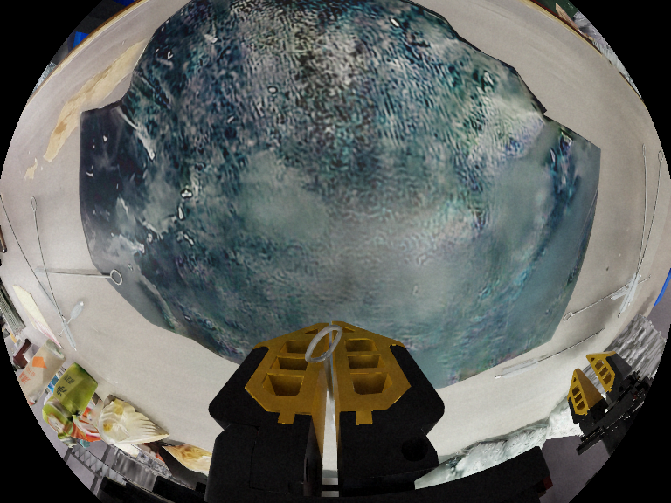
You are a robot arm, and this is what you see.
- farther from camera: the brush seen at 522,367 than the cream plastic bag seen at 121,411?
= No.
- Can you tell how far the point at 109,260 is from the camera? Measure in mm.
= 114
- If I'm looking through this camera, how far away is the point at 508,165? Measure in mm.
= 92
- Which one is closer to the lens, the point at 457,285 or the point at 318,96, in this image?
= point at 318,96
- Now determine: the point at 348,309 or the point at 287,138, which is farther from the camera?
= point at 348,309
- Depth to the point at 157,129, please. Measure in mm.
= 82
